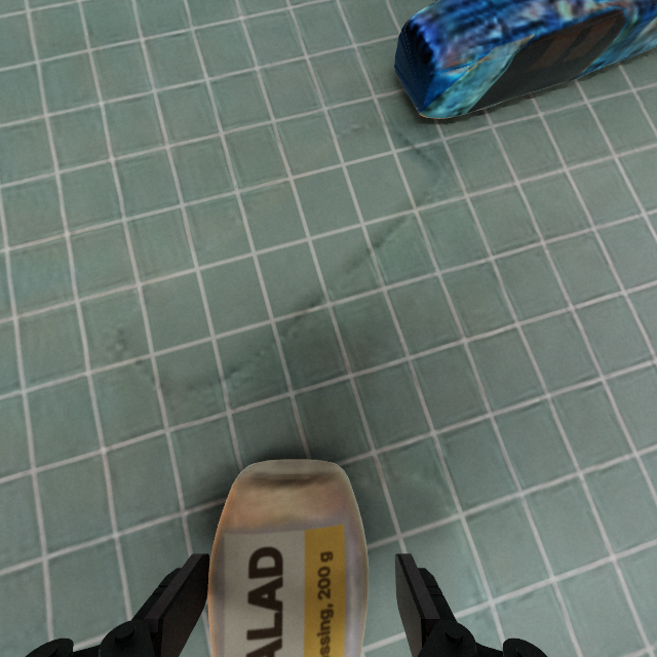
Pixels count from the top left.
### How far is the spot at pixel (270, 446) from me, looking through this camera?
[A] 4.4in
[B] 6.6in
B

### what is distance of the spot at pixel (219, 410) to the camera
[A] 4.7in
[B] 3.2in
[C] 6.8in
C

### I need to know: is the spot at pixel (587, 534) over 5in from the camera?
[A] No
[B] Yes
B

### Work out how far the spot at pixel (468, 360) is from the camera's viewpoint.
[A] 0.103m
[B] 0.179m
B

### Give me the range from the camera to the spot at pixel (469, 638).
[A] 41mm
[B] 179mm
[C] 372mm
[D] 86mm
D

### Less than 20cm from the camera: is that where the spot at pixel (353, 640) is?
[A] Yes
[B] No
A

